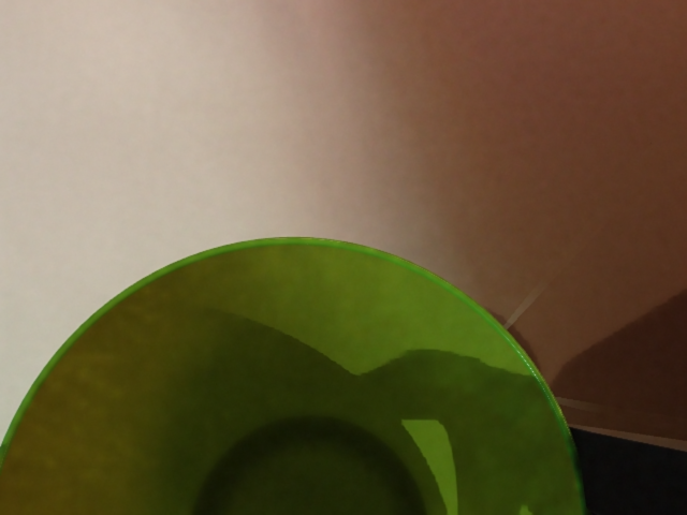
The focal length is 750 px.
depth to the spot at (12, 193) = 32.4cm
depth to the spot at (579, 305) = 30.4cm
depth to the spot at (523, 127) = 33.6cm
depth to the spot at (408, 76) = 34.6cm
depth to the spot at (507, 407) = 11.1cm
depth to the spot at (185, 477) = 15.7cm
